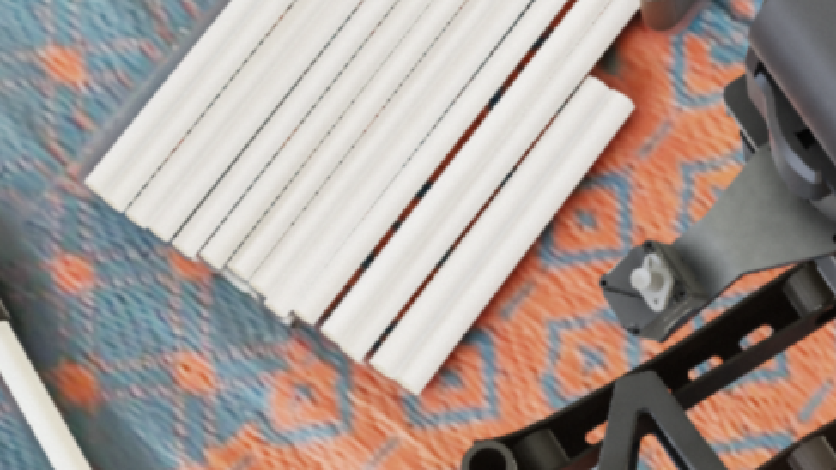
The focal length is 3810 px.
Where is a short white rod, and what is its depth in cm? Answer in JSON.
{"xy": [581, 156], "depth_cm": 183.1}
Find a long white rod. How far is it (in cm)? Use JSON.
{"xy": [256, 19], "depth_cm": 186.9}
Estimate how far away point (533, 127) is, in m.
1.840
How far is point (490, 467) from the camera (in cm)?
137.2
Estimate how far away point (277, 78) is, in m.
1.856
